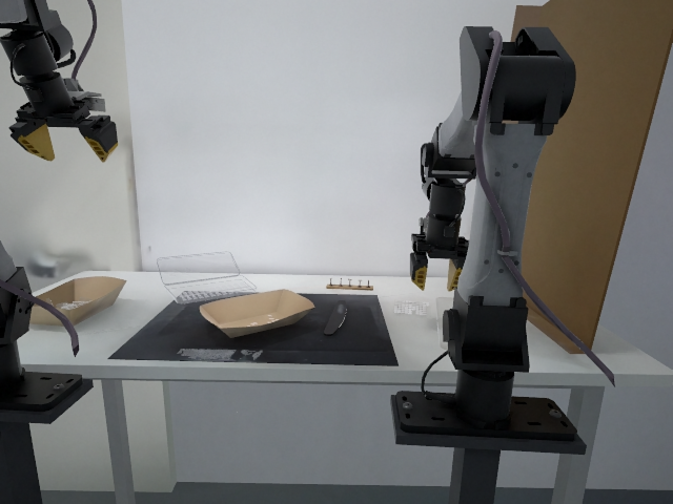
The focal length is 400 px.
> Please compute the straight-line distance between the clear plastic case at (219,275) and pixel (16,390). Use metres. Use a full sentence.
distance from the clear plastic case at (219,275) to pixel (16,390) is roughly 0.536 meters
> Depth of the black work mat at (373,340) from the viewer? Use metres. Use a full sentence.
The distance from the camera to the black work mat at (373,340) comes out to 0.707 meters.
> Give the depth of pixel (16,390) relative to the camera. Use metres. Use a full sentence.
The depth of pixel (16,390) is 0.505 meters.
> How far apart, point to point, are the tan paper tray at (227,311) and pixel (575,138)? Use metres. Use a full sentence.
The real-world distance between the tan paper tray at (227,311) and pixel (575,138) is approximately 0.748 meters.
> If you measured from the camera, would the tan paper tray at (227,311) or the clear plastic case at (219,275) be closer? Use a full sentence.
Comparing the tan paper tray at (227,311) and the clear plastic case at (219,275), the smaller distance from the camera belongs to the tan paper tray.
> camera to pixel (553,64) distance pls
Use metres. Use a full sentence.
The range from the camera to pixel (553,64) is 0.383 meters.
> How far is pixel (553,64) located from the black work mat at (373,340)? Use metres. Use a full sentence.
The black work mat at (373,340) lies at a distance from pixel (553,64) of about 0.488 meters.
